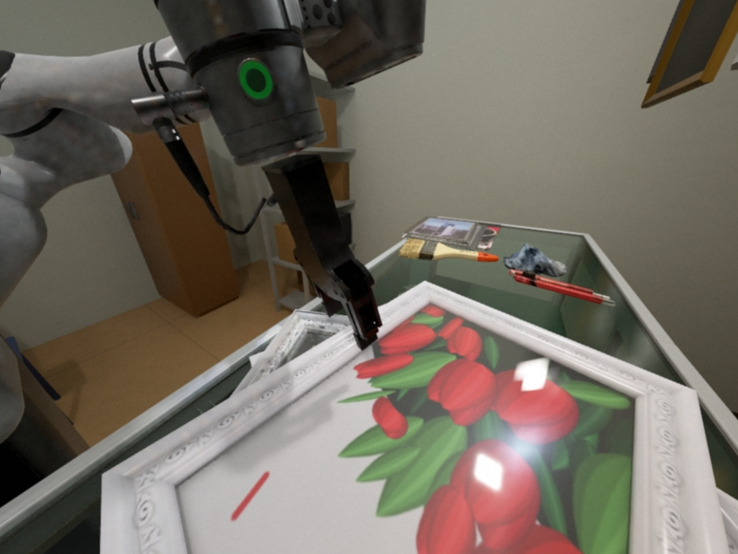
Input: Are the camera and the blue denim rag at [527, 262] separated by more than 100 centimeters?
Output: No.
Input: Is the wide cream brush at [438, 250] located more distant from the camera compared to the red utility knife at [590, 294]?
Output: Yes.
Input: So how far is the red utility knife at [590, 294] from the point at [481, 37]?
Output: Around 168.4 centimeters.
